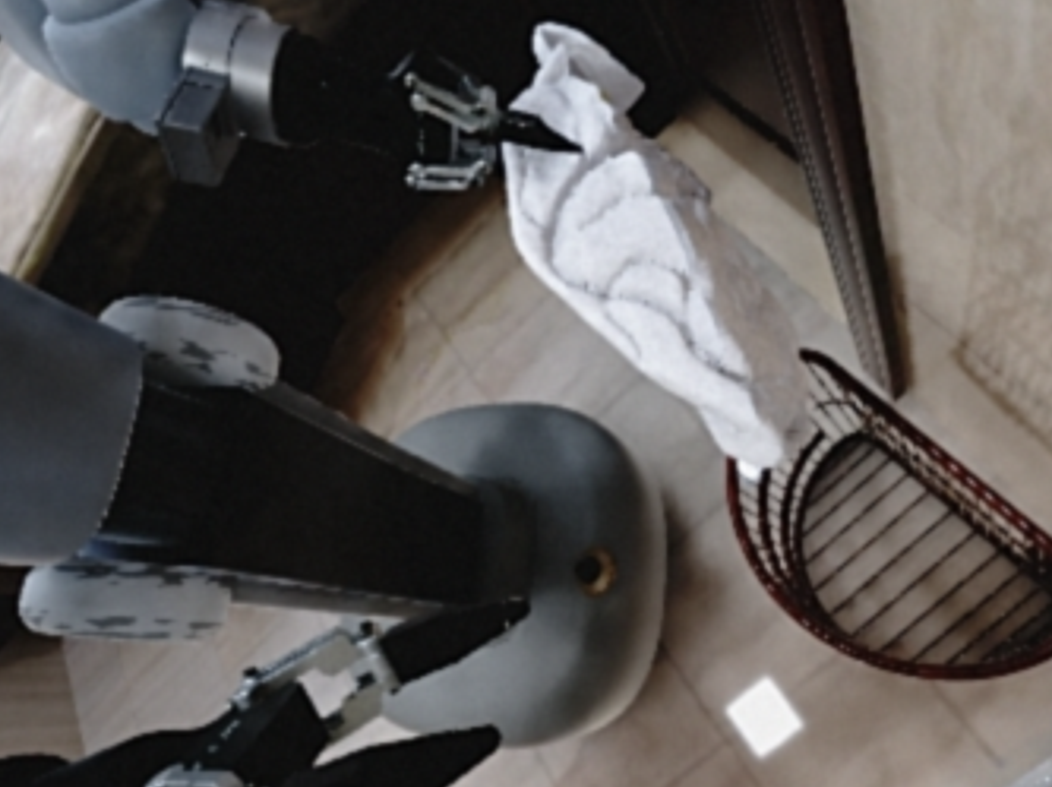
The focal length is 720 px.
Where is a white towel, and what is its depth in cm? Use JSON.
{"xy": [646, 254], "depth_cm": 47.5}
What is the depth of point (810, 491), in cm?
118.3
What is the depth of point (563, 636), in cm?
103.9
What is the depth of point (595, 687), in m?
1.032
